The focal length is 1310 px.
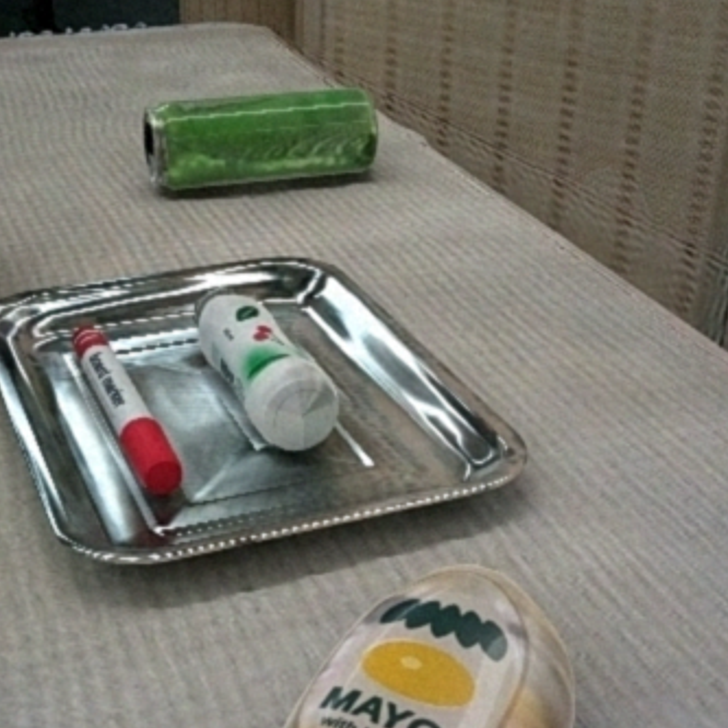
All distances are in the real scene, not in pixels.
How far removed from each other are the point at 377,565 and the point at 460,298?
0.25 metres

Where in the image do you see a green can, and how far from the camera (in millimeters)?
[278, 138], 851 millimeters

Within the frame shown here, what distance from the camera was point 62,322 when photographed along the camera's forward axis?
25.85 inches

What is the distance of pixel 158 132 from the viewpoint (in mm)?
831

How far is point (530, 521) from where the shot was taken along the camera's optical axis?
50.1 centimetres

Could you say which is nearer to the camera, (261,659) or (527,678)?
(527,678)

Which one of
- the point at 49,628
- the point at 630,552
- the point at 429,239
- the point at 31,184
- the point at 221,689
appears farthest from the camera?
the point at 31,184

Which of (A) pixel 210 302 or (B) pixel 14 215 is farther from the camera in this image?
(B) pixel 14 215

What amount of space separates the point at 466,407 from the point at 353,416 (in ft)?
0.17

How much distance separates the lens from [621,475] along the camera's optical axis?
533 mm

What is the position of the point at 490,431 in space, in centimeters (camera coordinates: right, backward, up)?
(5.2, -53.5, -2.8)

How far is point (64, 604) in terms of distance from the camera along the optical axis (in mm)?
454

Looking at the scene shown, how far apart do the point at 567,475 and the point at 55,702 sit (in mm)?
228

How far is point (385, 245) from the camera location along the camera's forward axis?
76.5 centimetres

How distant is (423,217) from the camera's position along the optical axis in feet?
2.69

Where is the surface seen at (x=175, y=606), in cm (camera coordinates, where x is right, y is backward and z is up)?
(-6.6, -45.4, -8.5)

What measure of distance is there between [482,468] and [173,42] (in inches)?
33.43

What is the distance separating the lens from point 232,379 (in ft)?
1.85
